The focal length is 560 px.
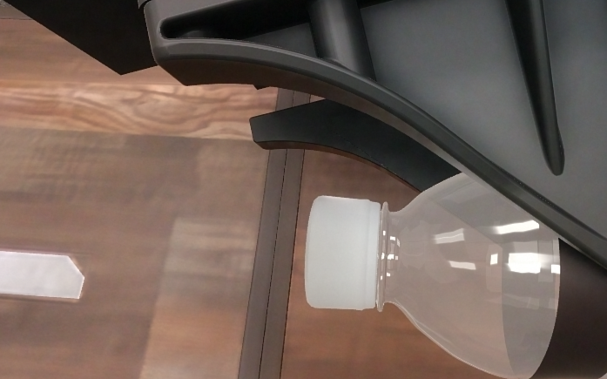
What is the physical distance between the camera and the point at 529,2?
10.9 cm

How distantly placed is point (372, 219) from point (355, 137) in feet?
0.202

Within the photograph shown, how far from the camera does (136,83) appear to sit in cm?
38.0

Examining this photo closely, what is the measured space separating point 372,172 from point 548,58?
0.226 meters

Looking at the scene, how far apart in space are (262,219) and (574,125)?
227 mm

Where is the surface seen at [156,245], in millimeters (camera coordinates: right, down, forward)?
(-86, 33, 327)

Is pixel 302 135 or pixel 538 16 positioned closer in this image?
pixel 538 16

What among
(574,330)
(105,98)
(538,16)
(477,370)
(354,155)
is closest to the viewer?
(538,16)

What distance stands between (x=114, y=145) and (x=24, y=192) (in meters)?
0.062

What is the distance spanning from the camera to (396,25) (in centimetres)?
12.2

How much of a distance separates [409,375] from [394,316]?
0.031 meters

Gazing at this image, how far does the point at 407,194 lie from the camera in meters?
0.329

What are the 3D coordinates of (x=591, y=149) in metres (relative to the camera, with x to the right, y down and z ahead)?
(0.061, -0.008, 0.118)

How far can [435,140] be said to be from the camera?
0.115 metres

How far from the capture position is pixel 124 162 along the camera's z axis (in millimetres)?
353

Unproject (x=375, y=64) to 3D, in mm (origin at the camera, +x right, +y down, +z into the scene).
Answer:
(16, -28, 122)

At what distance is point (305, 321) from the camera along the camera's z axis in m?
0.300

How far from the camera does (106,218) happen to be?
33.7 cm

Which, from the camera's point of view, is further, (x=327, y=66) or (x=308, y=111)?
(x=308, y=111)

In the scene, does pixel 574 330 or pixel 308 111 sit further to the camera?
pixel 308 111

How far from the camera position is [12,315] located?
31.5 centimetres

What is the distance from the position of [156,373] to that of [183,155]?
0.132 meters

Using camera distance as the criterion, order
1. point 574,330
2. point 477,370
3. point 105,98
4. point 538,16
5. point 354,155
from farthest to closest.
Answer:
point 105,98 → point 477,370 → point 354,155 → point 574,330 → point 538,16
